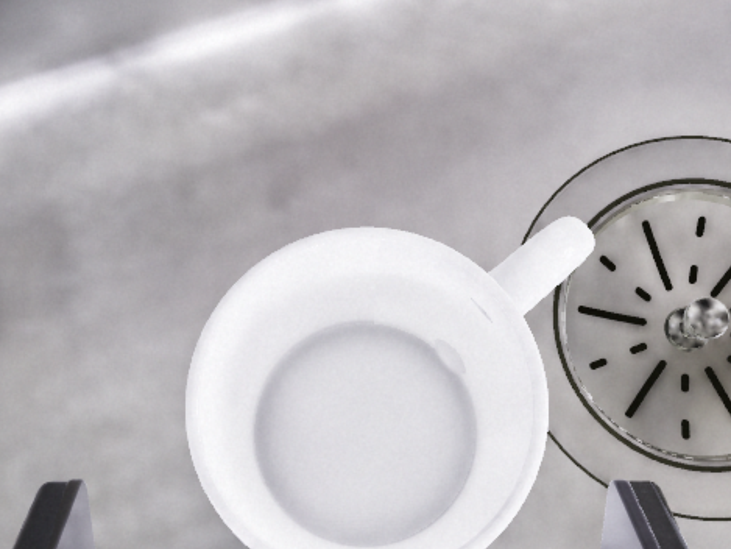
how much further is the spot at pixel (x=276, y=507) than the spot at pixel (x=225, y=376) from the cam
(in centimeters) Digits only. 4.0
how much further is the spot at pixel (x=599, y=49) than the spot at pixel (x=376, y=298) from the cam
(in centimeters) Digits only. 5.4
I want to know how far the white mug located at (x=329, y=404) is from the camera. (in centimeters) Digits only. 26.9
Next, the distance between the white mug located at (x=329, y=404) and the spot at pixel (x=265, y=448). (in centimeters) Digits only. 2.1
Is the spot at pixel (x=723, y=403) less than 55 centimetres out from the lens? yep
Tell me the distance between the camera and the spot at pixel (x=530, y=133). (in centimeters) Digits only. 29.5
